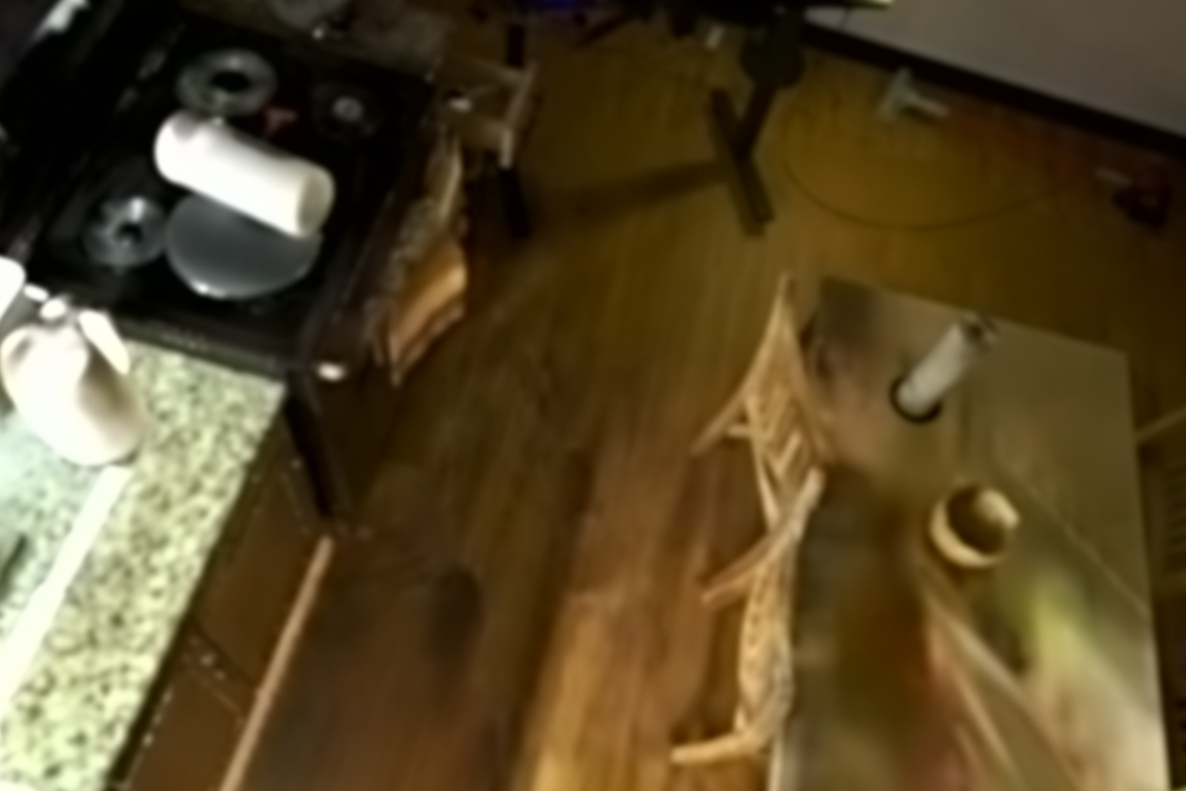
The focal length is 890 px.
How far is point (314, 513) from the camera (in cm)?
212.8
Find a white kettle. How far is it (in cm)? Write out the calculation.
Location: (92, 400)
Edge pixels: (40, 315), (112, 461)
Span in pixels = √((112 - 40)² + (461 - 315)²) = 163 px
Physical span ≈ 26.0 cm
Distance = focal length · physical span / span in pixels = 890 · 26.0 / 163 = 142.0 cm
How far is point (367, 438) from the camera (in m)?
2.077
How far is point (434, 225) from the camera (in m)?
1.843
